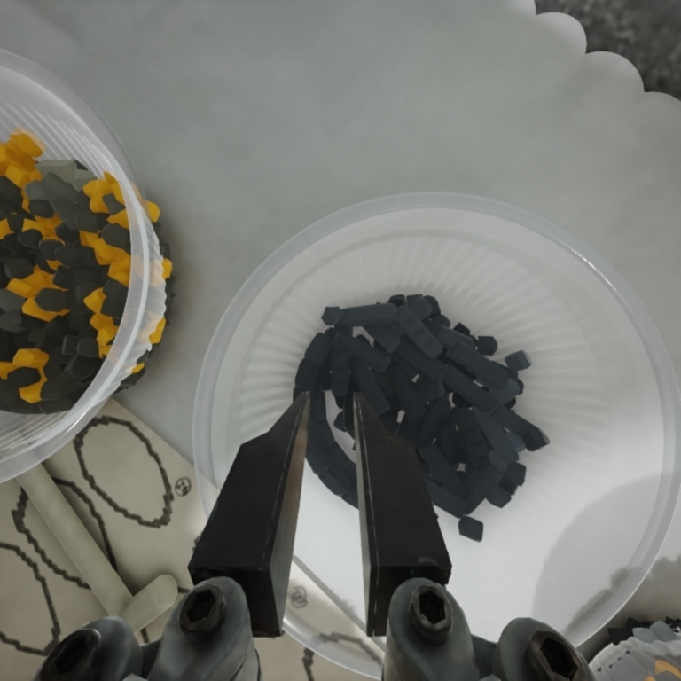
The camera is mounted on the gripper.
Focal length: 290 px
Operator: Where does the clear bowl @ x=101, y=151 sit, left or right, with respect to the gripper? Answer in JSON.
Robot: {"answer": "left"}
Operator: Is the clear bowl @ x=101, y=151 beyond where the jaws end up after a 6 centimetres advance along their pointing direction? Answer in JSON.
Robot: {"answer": false}
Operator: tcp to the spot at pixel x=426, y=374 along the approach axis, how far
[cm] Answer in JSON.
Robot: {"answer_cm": 2.9}
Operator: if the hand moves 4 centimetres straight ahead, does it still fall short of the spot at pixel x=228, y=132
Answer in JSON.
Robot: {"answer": true}
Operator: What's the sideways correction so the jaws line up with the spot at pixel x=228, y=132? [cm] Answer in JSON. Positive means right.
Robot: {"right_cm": -5.5}
